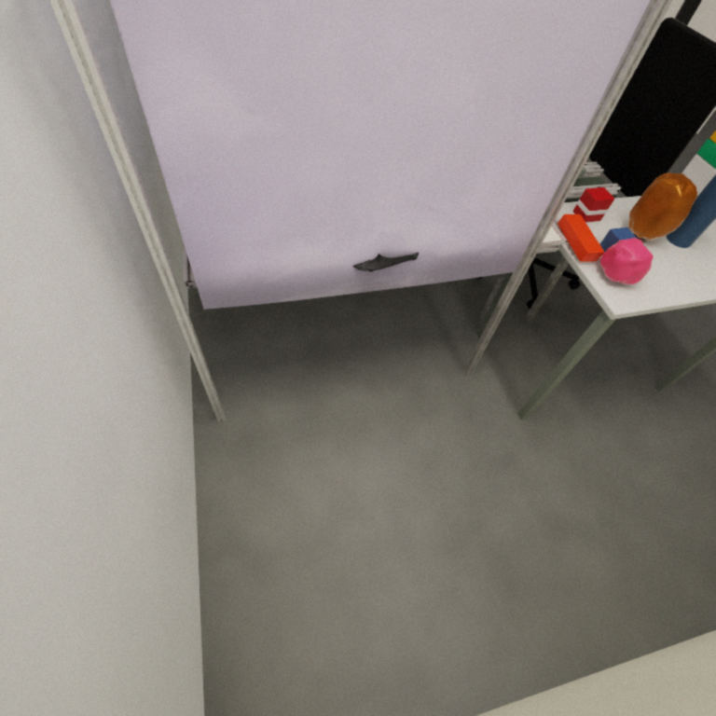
- Say whether the point at <367, 581> is located less than 100 centimeters from the camera that shot this. (yes/no)
- No
- Judging by depth only, is the point at <307, 323> nearer to the viewer than the orange box near <587, 241>? (yes/no)
- No
- Depth comparison between the point at <552, 206> and the point at <412, 525>: which is farther?
- The point at <412, 525>
- which one closer to camera, the point at <354, 375> or the black cloth garment near <378, 265>?
- The black cloth garment near <378, 265>
- Quick one: the point at <607, 230> nearer the lens than the pink bag near <628, 261>? (yes/no)
- No
- The point at <185, 310> — depth?
- 124 centimeters
